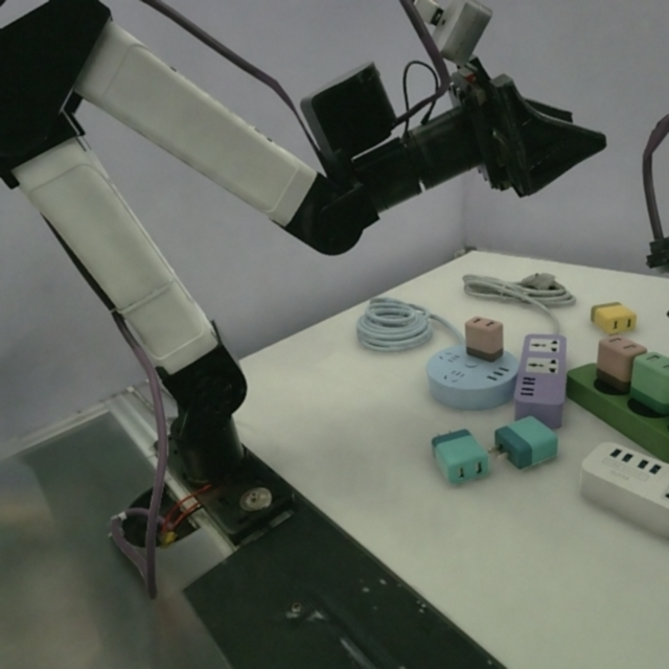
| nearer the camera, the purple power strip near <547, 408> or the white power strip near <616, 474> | The white power strip. |
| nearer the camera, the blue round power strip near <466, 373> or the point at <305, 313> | The blue round power strip near <466, 373>. |
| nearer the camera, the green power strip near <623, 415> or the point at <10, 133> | The point at <10, 133>. |
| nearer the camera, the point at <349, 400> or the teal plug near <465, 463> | The teal plug near <465, 463>. |
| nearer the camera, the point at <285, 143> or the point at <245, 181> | The point at <245, 181>. |
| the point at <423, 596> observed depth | 14.7 inches. |
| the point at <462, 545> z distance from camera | 16.1 inches. |
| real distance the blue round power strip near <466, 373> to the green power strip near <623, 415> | 6.5 inches. |
